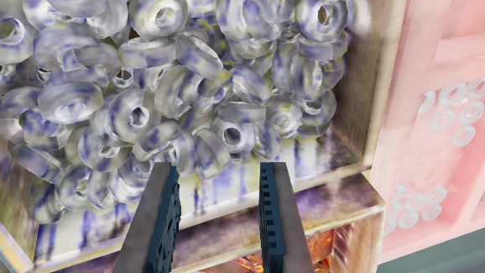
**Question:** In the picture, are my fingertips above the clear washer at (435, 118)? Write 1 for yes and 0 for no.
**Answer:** 0

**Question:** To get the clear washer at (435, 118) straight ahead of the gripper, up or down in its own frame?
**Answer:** down

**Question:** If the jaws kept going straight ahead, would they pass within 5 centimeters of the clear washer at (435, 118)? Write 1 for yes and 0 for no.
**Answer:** 0

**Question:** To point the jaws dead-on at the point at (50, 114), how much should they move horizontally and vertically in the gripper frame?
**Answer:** left by 6.2 centimeters / up by 2.4 centimeters

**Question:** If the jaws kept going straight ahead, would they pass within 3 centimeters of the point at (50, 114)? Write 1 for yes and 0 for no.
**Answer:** 0

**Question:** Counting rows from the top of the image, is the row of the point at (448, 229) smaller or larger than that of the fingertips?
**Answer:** larger

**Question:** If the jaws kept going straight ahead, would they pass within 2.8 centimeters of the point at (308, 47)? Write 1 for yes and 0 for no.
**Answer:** 0

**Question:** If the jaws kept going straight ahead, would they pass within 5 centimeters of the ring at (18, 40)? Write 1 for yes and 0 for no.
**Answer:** 0

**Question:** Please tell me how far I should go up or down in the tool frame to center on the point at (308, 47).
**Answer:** up by 4.0 centimeters

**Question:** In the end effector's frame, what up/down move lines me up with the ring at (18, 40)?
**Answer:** up by 5.2 centimeters

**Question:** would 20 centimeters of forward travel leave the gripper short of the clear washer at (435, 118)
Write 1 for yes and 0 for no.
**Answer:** 0

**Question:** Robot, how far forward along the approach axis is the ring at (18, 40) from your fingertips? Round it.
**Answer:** 1 centimeter

